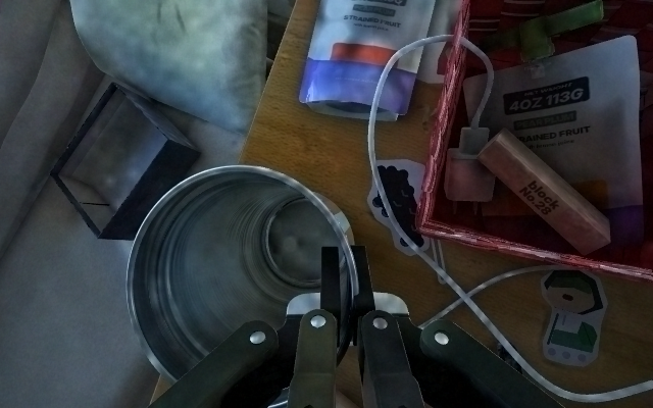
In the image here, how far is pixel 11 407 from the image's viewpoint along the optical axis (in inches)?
38.79

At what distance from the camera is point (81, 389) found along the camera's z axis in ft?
3.111

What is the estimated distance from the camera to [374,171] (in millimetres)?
180

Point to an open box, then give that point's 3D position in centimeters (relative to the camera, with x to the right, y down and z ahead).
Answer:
(92, 169), at (-67.2, -9.8, 100.7)

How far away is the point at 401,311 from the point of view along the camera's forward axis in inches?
4.84

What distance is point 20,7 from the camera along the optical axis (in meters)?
0.930

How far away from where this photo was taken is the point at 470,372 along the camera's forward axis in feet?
0.322

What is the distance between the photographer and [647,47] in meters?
0.188

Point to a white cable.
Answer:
(617,396)

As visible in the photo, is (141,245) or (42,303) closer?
(141,245)

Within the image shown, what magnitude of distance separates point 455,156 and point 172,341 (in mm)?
181

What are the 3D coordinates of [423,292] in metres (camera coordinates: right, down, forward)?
(0.067, 0.061, 0.242)

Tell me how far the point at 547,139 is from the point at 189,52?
804mm

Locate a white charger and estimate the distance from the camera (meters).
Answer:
(461, 164), 0.209 meters

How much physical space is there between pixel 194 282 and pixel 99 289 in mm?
1023

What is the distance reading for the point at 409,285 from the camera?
244mm

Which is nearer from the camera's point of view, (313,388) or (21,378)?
(313,388)

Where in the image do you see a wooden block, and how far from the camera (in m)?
(580,219), 0.177 m

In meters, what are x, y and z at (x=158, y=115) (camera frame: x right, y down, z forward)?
(-0.446, -0.234, 0.932)

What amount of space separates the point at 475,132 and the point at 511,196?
0.156ft

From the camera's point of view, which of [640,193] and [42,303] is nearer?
[640,193]
